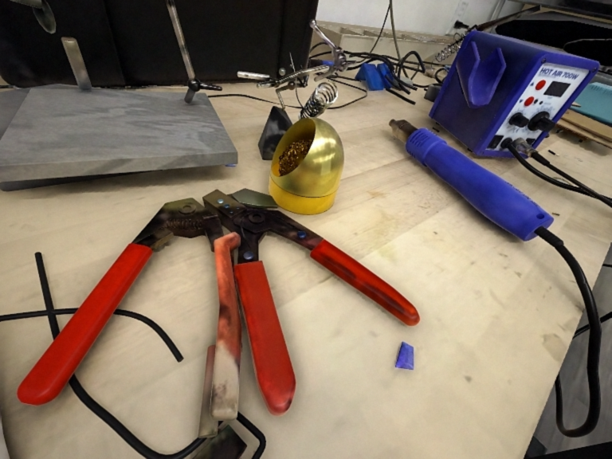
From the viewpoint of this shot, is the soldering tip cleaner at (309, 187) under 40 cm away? Yes.
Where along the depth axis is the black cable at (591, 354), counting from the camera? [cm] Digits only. 21.2
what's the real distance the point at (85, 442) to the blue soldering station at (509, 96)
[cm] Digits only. 50.3
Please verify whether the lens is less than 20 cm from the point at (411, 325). Yes.
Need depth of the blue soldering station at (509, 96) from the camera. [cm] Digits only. 34.7
